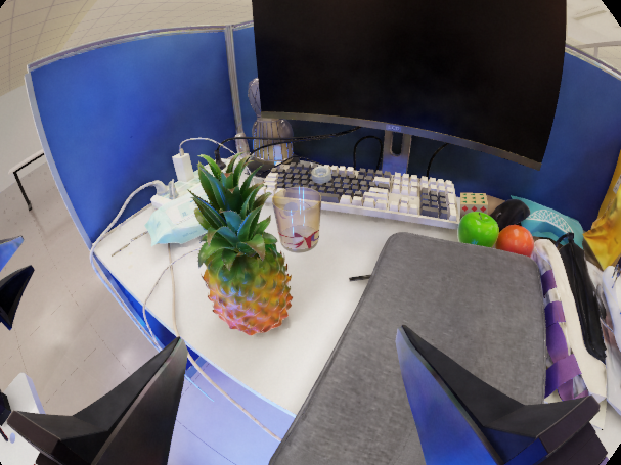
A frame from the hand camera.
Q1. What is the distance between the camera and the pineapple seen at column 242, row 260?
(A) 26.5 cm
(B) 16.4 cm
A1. A

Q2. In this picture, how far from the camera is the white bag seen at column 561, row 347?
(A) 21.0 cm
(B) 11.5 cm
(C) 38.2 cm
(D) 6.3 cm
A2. A

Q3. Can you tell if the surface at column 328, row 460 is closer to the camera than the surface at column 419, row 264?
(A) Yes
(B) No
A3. A

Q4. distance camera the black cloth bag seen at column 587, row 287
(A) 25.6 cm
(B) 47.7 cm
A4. A

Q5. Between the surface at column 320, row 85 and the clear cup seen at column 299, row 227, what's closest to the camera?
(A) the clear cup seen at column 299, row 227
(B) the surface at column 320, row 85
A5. A

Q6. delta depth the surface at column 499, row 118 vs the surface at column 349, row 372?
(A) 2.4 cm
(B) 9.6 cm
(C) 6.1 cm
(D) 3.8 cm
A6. B

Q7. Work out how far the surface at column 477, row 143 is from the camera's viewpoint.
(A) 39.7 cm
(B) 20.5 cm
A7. A

